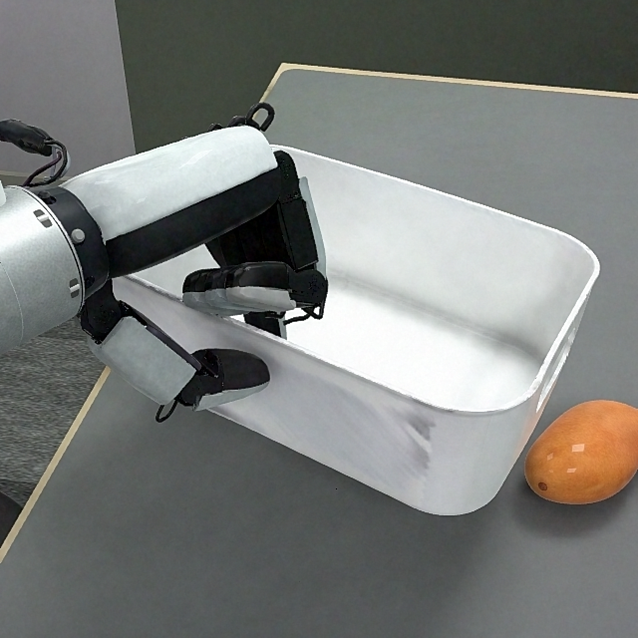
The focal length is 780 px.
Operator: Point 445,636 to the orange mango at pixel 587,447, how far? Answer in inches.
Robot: About 6.3 in.
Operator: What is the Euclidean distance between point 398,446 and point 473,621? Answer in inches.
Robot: About 6.4 in.
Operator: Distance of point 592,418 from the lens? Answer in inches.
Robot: About 22.1 in.
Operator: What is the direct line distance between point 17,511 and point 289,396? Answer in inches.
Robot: About 37.7 in.
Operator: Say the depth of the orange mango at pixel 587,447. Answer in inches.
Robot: About 21.1 in.
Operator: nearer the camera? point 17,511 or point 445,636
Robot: Point 445,636.
